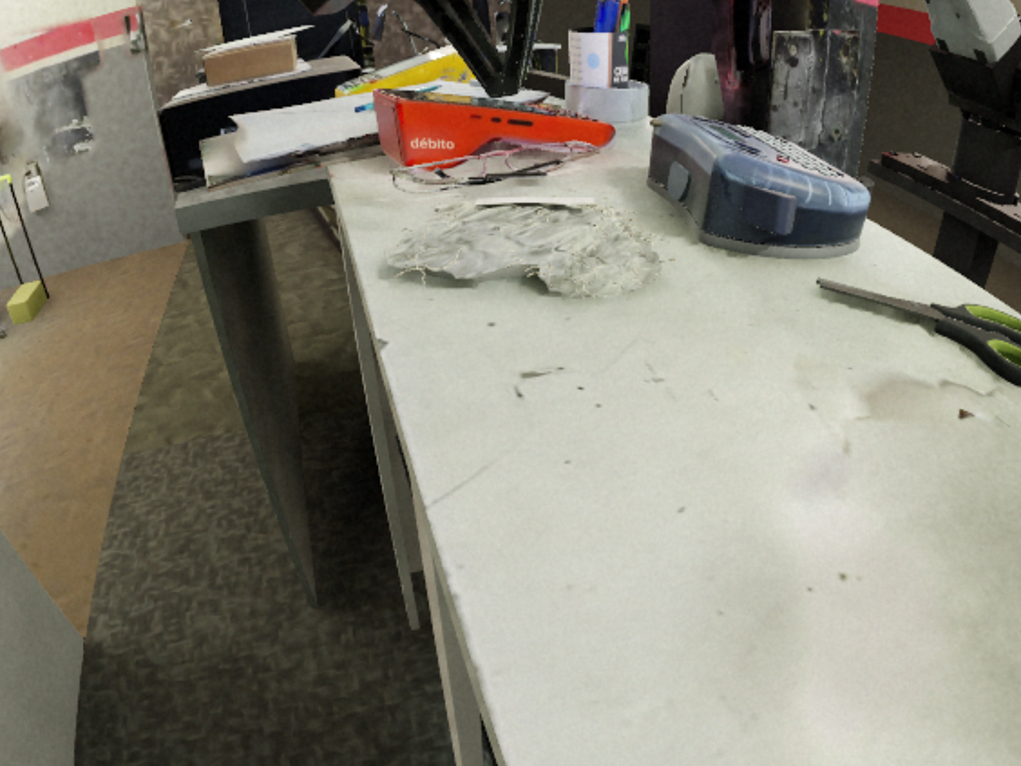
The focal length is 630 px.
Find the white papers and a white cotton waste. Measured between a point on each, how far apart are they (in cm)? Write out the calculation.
White papers: at (288, 131), depth: about 55.4 cm
White cotton waste: at (627, 261), depth: about 29.7 cm
Difference across the image: about 31.5 cm
Depth difference = 55.4 - 29.7 = 25.7 cm
Distance = sqrt(difference across the image^2 + depth difference^2) = sqrt(31.5^2 + 25.7^2) = 40.7 cm
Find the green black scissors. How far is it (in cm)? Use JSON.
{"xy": [987, 343], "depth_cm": 23.5}
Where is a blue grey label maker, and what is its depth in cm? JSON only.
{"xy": [761, 209], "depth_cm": 30.4}
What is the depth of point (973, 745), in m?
0.106
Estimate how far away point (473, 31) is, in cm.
29.0
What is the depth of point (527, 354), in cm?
25.7
